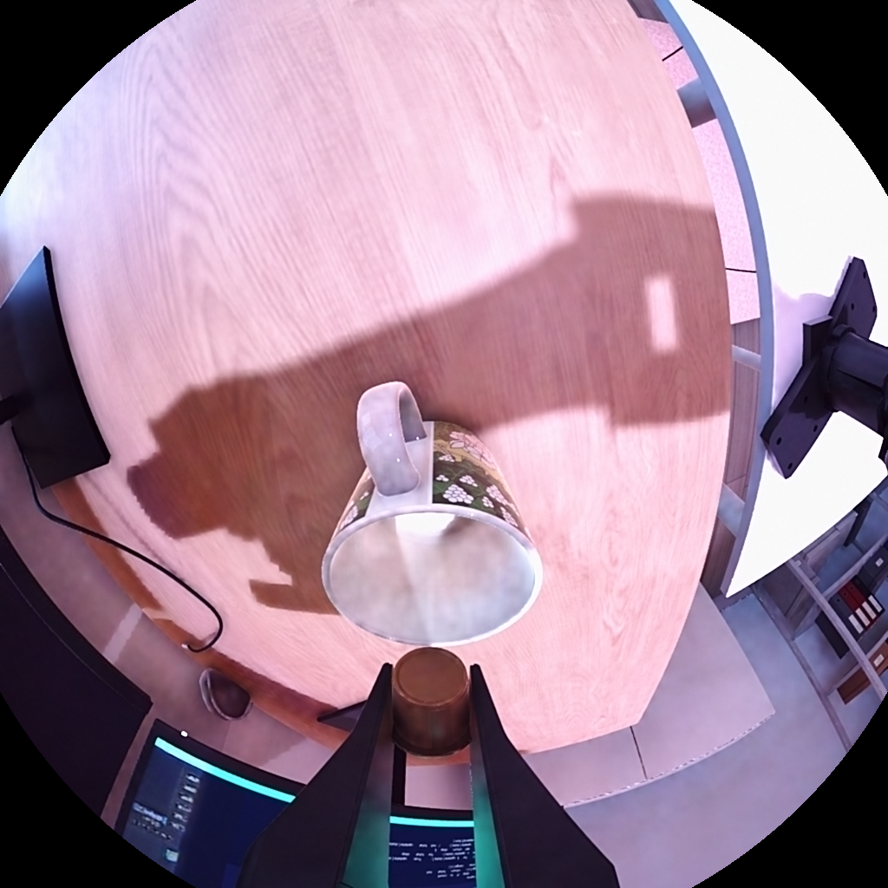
(1) How broad is the floral coffee cup @ column 416, row 508?
A. 539 mm
B. 133 mm
C. 66 mm
D. 268 mm
Solution: C
(2) Which is at less depth: the black cable @ column 76, row 527 or the brown coffee capsule @ column 430, row 721?
A. the brown coffee capsule
B. the black cable
Solution: A
(3) Distance between the floral coffee cup @ column 416, row 508 and the black cable @ column 76, row 527 please
A. 970 mm
B. 512 mm
C. 271 mm
D. 1834 mm
Solution: C
(4) From the camera, how far is the floral coffee cup @ column 416, row 508?
A. 52 mm
B. 103 mm
C. 26 mm
Solution: B
